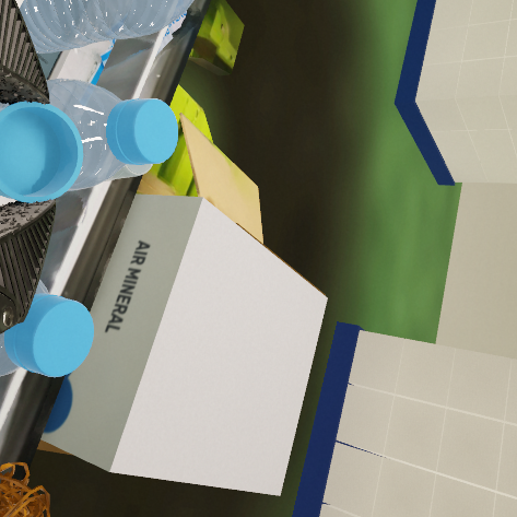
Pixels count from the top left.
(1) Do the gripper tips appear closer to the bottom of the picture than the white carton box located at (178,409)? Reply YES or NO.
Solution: NO.
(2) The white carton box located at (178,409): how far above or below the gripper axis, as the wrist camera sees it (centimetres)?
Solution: 24.5 cm down.
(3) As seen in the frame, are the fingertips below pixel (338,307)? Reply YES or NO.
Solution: NO.
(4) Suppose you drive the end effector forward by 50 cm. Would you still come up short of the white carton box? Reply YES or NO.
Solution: NO
